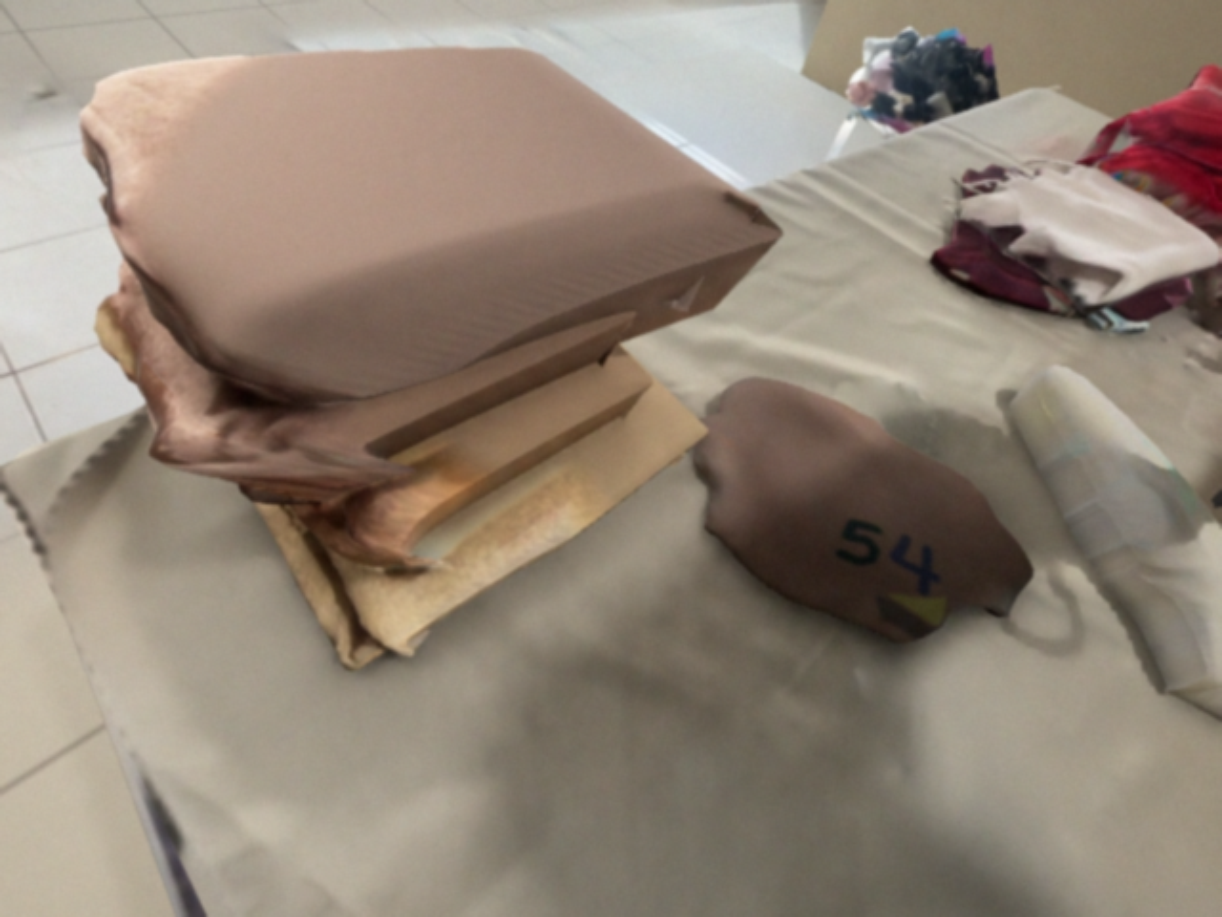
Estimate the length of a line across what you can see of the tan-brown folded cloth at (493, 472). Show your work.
True size ~ 19.1 cm
Edges: (334, 551), (637, 402)
Size in the image = sqrt((637 - 334)**2 + (551 - 402)**2) = 338 px
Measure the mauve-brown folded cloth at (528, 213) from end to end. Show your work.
True size ~ 23.5 cm
Edges: (114, 239), (753, 199)
Size in the image = sqrt((753 - 114)**2 + (239 - 199)**2) = 640 px
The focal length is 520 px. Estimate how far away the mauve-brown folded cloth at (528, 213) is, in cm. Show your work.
Depth = focal length * true size / size in the image = 520 * 23.5 / 640 = 19.1 cm
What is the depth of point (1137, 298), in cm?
59.1
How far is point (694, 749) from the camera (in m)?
0.29
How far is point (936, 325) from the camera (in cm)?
52.9
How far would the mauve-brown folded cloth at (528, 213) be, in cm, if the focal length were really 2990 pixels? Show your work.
Depth = focal length * true size / size in the image = 2990 * 23.5 / 640 = 109.8 cm
